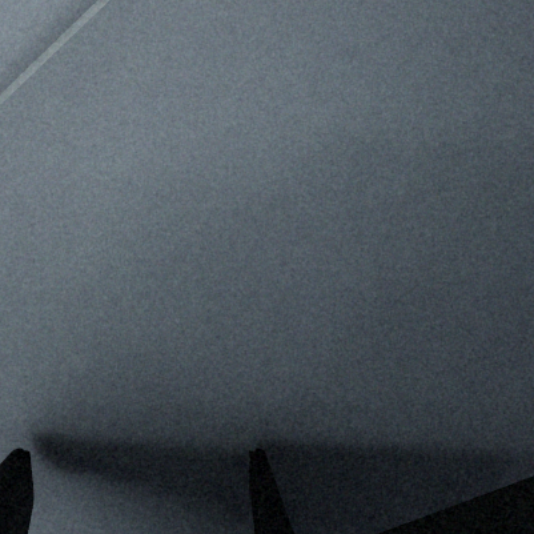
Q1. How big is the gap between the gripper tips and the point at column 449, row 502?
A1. About 6.4 centimetres.

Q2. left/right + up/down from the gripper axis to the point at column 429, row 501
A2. Right by 5.8 centimetres; down by 1.1 centimetres.

